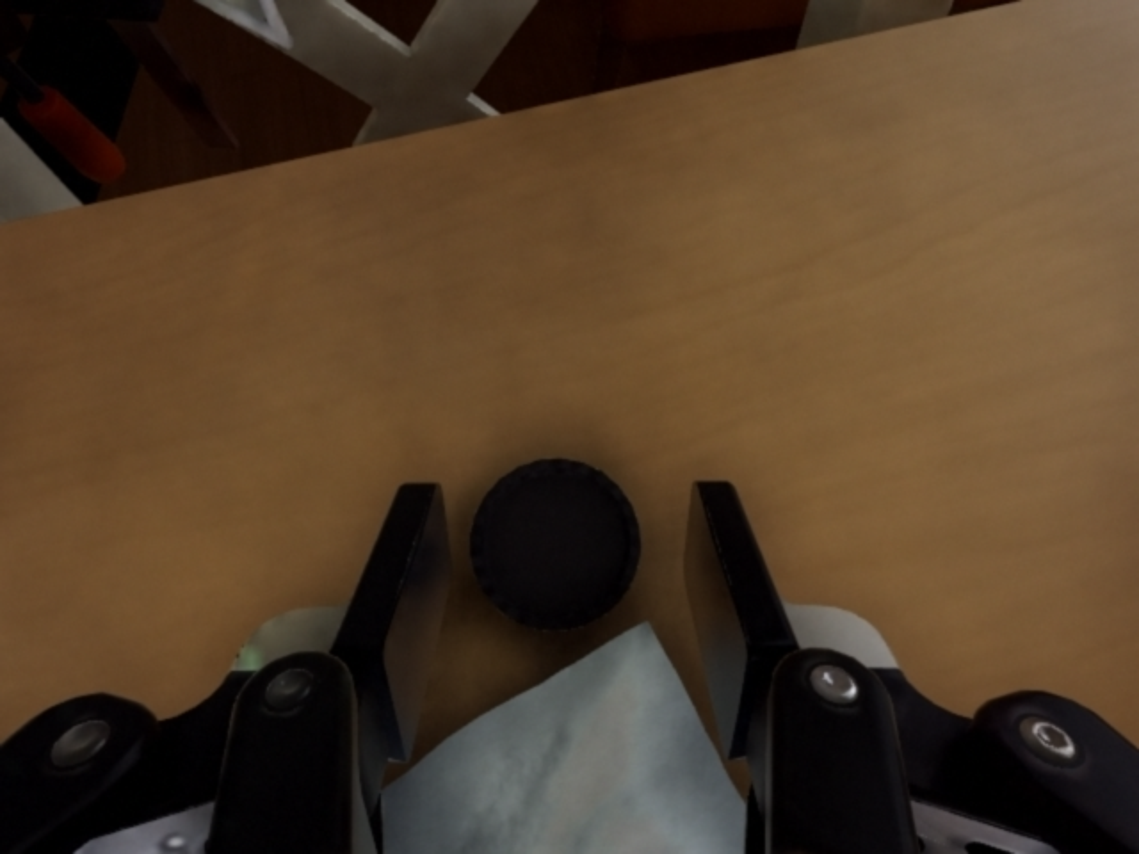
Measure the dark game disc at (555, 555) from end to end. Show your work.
Actual span ≈ 3.3 cm
Opposite edges: (555, 457), (555, 631)
Span in pixels = 631 - 457 = 174 px
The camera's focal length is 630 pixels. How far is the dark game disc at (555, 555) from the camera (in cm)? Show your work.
Depth = focal length · actual span / span in pixels = 630 · 3.3 / 174 = 11.9 cm
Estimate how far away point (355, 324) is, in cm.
14.3
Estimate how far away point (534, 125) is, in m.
0.158
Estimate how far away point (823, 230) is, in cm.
14.8
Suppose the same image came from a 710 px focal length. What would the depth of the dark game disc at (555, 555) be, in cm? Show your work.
Depth = focal length · actual span / span in pixels = 710 · 3.3 / 174 = 13.5 cm
